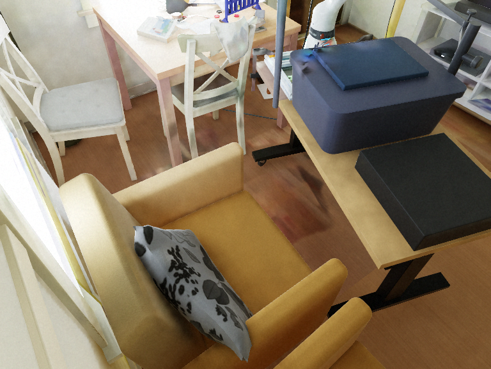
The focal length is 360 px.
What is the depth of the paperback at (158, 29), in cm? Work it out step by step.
Actual size ≈ 22.5 cm
Edges: (138, 27), (180, 32)
Size in the image = √((180 - 138)² + (32 - 27)²) = 42 px
Depth = focal length × actual size / size in the image = 360 × 22.5 / 42 = 192.9 cm
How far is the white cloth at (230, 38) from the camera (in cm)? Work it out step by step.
Actual size ≈ 16.9 cm
Edges: (227, 23), (235, 60)
Size in the image = √((235 - 227)² + (60 - 23)²) = 38 px
Depth = focal length × actual size / size in the image = 360 × 16.9 / 38 = 160.1 cm
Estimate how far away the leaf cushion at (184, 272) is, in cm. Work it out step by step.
Actual size ≈ 46.9 cm
Edges: (150, 225), (247, 359)
Size in the image = √((247 - 150)² + (359 - 225)²) = 165 px
Depth = focal length × actual size / size in the image = 360 × 46.9 / 165 = 102.3 cm
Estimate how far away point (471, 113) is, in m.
2.782
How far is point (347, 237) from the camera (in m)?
2.023
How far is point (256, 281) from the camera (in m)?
1.353
